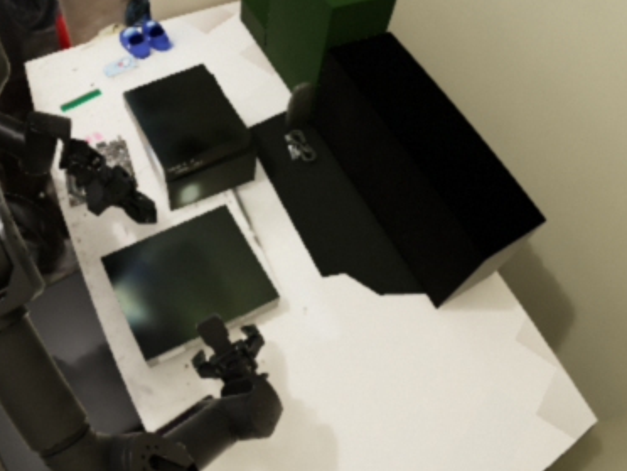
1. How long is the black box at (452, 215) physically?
Roughly 659 millimetres at its longest.
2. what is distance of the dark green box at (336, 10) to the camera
I'd say 1198 millimetres.
